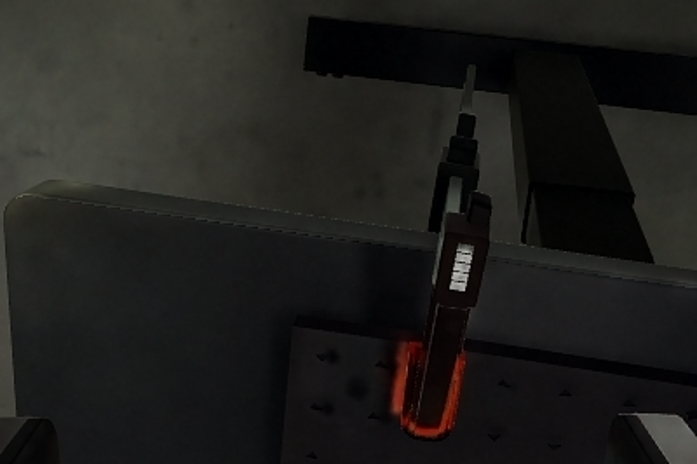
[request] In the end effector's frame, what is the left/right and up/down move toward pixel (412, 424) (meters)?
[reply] Right by 0.034m and down by 0.113m.
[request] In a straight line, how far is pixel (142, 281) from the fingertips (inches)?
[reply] Roughly 12.6in.
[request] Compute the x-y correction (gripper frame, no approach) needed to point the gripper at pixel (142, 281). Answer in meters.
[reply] Left by 0.083m and down by 0.063m.
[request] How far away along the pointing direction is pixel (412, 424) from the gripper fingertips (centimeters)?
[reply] Roughly 26.0cm.
